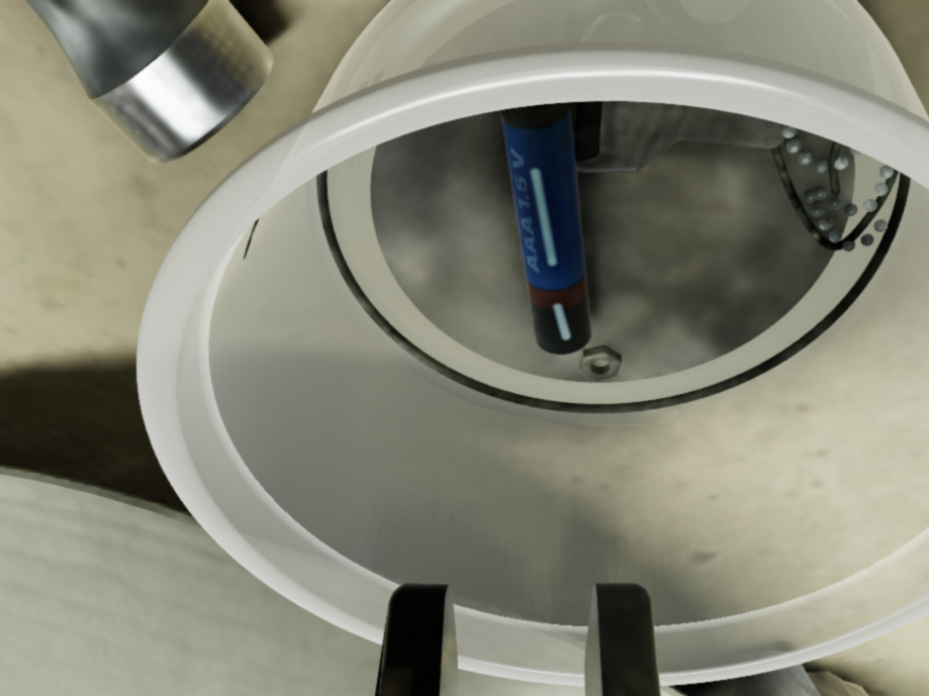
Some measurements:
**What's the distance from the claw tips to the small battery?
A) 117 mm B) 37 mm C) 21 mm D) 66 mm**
D

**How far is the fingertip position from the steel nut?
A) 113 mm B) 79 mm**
B

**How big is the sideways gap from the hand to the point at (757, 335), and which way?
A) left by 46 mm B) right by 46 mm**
B

